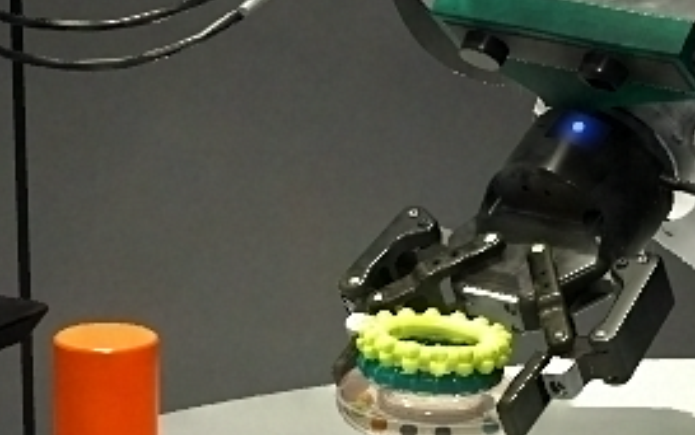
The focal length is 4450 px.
<question>From the dark green ring at (428, 385), how far is the spot at pixel (240, 408)? Tell me briefly.</question>
<answer>My estimate is 0.38m.</answer>
<question>Where along the depth axis is the dark green ring at (428, 385), counting from the camera? Tell me briefly.</question>
<answer>Approximately 1.93m.</answer>
<question>The spot at pixel (589, 395) or the spot at pixel (301, 118): which one is nearer the camera? Tell me briefly.</question>
<answer>The spot at pixel (589, 395) sits closer.</answer>
<question>Estimate how far from the lens the spot at pixel (655, 367) is. Tell me briefly.</question>
<answer>Around 2.35m.</answer>
<question>Does the spot at pixel (240, 408) lie beyond 1m of the camera? Return a boolean.</question>
<answer>True</answer>
<question>What's the z-distance of the spot at pixel (614, 47) from the camera? Tell me briefly.</question>
<answer>Maybe 1.95m.</answer>
